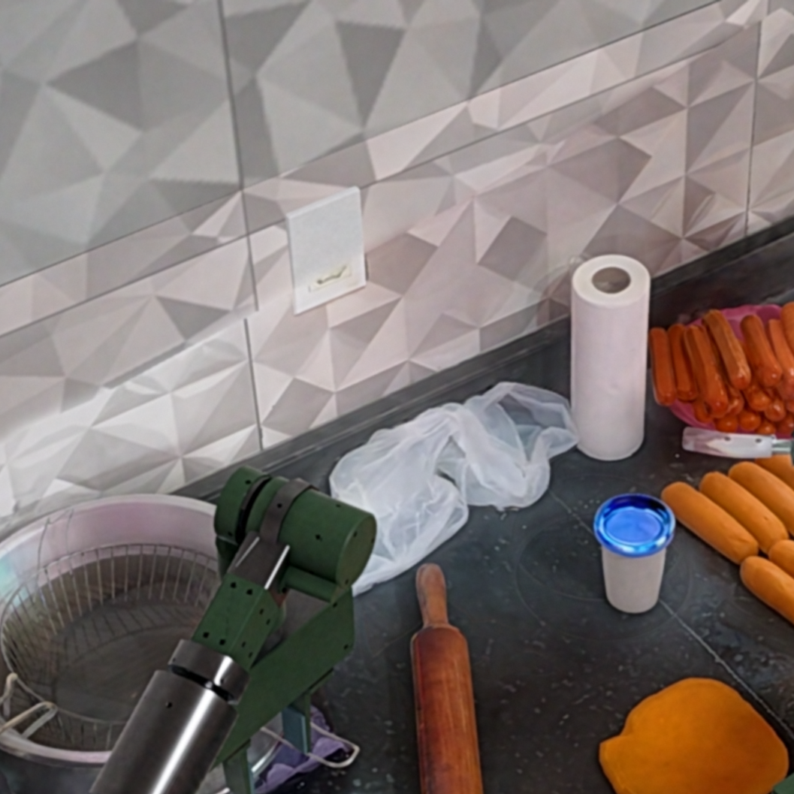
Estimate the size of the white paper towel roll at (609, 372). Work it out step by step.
Physical size ~ 21.6 cm
Edge pixels: (609, 459), (610, 255)
Size in pixels = sqrt((610 - 609)**2 + (459 - 255)**2) = 204 px
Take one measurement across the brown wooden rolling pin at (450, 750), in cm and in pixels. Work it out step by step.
Physical size ~ 5.2 cm
Edge pixels: (419, 754), (477, 748)
Size in pixels = sqrt((477 - 419)**2 + (754 - 748)**2) = 58 px
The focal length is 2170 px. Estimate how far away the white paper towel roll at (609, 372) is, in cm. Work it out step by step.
Distance = focal length * physical size / size in pixels = 2170 * 21.6 / 204 = 229.8 cm
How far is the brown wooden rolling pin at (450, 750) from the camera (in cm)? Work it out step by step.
Distance = focal length * physical size / size in pixels = 2170 * 5.2 / 58 = 194.6 cm
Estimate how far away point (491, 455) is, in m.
2.19
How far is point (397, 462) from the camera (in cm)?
213.2
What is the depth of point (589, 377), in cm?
216.1
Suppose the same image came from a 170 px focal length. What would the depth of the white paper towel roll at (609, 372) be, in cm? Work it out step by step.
Distance = focal length * physical size / size in pixels = 170 * 21.6 / 204 = 18.0 cm
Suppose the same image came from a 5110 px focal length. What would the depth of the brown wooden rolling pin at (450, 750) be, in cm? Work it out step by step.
Distance = focal length * physical size / size in pixels = 5110 * 5.2 / 58 = 458.1 cm
